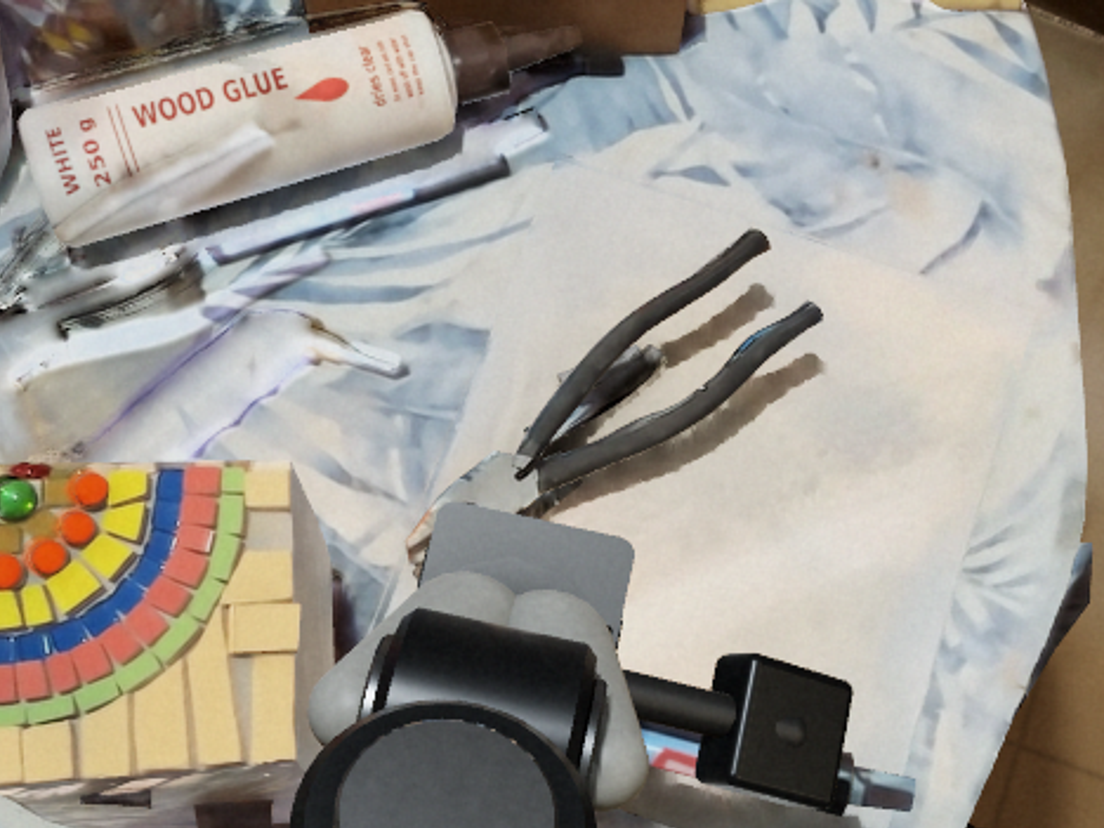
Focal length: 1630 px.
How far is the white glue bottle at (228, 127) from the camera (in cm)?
72.5
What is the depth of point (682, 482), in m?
0.721
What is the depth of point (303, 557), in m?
0.567
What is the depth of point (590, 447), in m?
0.689
